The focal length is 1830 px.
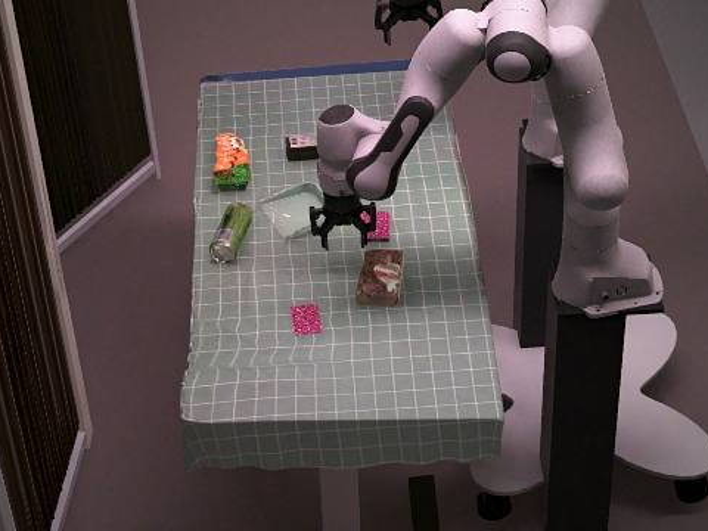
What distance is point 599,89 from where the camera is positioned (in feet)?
11.173

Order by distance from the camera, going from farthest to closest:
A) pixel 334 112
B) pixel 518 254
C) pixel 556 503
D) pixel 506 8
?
pixel 518 254, pixel 556 503, pixel 334 112, pixel 506 8

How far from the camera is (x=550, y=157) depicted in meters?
4.085

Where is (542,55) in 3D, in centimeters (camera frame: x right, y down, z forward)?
(33.9, -37.8, 330.9)

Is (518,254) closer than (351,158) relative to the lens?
No

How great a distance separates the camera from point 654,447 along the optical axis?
420.4cm

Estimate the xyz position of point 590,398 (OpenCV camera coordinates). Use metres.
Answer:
(0.500, 0.282, 3.885)

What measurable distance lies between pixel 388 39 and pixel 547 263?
27.84 inches

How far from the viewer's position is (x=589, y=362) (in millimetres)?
3814

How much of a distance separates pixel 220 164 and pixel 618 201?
3.267ft

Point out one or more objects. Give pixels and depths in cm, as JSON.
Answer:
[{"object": "green drink can", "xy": [233, 229], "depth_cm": 387.0}, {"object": "brown patterned box", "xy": [387, 264], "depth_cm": 379.8}]

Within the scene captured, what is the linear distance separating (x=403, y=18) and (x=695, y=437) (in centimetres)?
118.6

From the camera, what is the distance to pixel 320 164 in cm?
364.7

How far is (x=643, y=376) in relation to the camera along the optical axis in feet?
14.369

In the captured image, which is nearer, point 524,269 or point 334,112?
point 334,112

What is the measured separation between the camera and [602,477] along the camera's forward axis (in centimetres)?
404.5

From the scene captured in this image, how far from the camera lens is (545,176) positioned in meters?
4.126

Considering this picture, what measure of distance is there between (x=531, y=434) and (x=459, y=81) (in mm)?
1123
